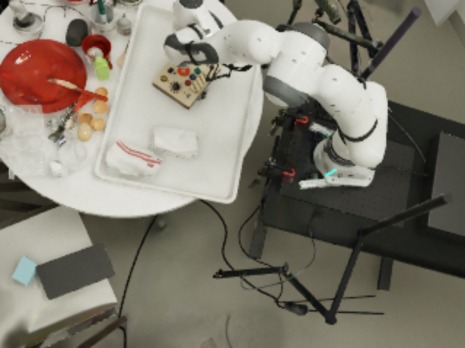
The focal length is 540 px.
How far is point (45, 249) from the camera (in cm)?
187.2
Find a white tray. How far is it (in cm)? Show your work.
Pixel: (228, 107)
Endpoints: (116, 88), (249, 121)
Span in pixels = sqrt((249 - 116)^2 + (121 - 88)^2) = 137 px
Actual span: about 44.7 cm
Depth = focal length * actual span / span in pixels = 540 * 44.7 / 137 = 176.2 cm
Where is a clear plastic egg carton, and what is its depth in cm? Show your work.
Pixel: (26, 136)
Endpoints: (24, 104), (28, 176)
Span in pixels = sqrt((28 - 24)^2 + (176 - 104)^2) = 72 px
Actual span: about 22.5 cm
Depth = focal length * actual span / span in pixels = 540 * 22.5 / 72 = 168.8 cm
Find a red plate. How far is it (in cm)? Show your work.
Pixel: (25, 74)
Endpoints: (34, 104), (53, 39)
Span in pixels = sqrt((53 - 34)^2 + (104 - 39)^2) = 68 px
Actual span: about 22.7 cm
Depth = focal length * actual span / span in pixels = 540 * 22.7 / 68 = 180.3 cm
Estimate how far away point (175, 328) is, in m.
2.350
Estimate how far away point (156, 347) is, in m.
2.311
